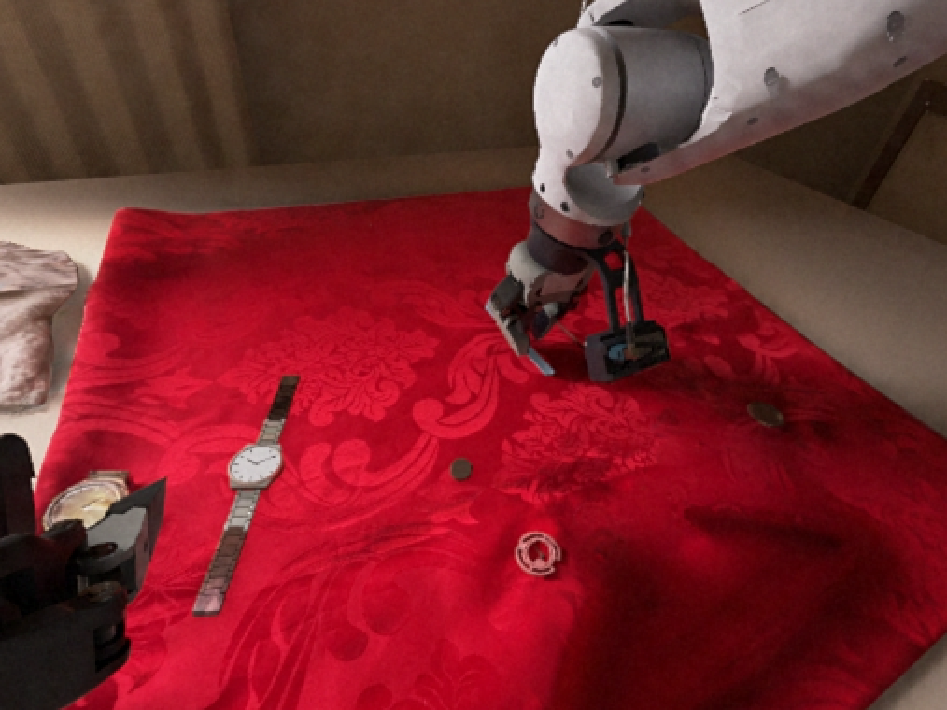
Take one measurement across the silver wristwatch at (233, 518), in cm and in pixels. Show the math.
Physical span ≈ 19.6 cm
Edge pixels: (192, 611), (297, 375)
Apparent span = √((297 − 192)² + (611 − 375)²) = 258 px
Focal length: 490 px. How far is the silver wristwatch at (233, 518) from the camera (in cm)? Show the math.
Distance = focal length × physical span ÷ apparent span = 490 × 19.6 ÷ 258 = 37.2 cm
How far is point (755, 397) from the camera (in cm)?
49.0
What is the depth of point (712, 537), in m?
0.361
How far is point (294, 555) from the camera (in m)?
0.317
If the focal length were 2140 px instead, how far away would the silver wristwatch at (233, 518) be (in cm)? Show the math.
Distance = focal length × physical span ÷ apparent span = 2140 × 19.6 ÷ 258 = 162.6 cm
